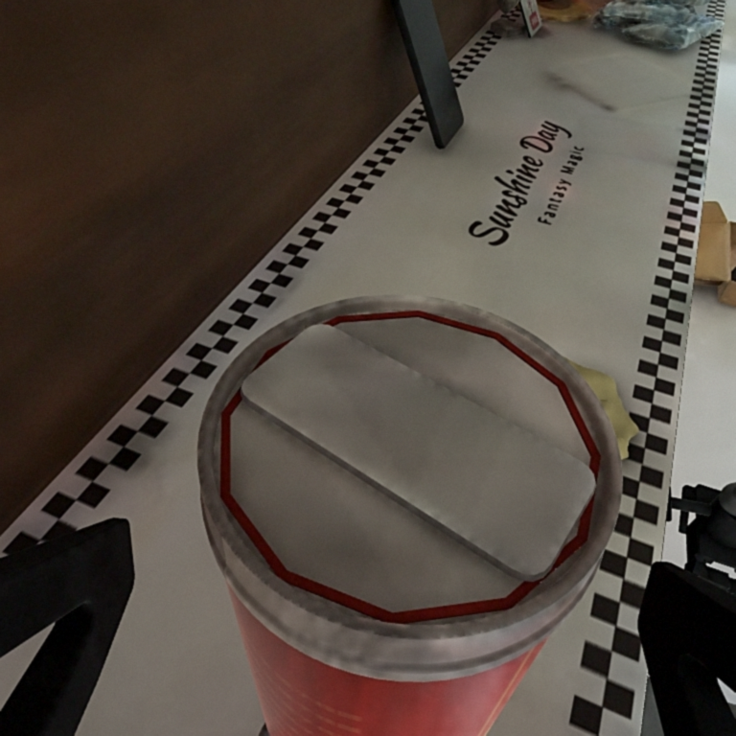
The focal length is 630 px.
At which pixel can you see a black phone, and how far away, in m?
(423, 33), 0.615 m

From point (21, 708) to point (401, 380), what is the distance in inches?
2.87

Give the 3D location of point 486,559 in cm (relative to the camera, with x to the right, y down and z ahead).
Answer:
(1.6, 2.6, 8.4)

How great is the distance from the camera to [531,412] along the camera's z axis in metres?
0.103

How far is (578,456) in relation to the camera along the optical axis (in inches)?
3.82

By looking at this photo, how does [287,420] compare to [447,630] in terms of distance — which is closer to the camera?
[447,630]

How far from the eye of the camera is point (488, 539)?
0.084m

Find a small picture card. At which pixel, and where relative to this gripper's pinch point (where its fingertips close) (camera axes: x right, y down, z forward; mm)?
(532, 15), offset (237, -550, 805)

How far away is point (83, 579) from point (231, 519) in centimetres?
2.6

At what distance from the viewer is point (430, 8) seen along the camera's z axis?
63.0 cm

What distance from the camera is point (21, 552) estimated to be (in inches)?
3.38

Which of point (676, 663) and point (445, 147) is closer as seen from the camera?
point (676, 663)

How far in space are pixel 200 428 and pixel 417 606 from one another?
41mm

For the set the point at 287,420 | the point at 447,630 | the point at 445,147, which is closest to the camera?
the point at 447,630

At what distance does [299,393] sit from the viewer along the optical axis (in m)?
0.101

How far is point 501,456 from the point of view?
0.308ft

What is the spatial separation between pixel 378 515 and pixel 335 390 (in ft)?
0.074

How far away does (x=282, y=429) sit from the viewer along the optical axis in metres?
0.098

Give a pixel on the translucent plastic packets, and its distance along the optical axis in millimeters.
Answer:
(653, 13), 907 millimeters

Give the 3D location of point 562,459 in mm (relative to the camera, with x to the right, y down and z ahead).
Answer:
(29, 14, 94)
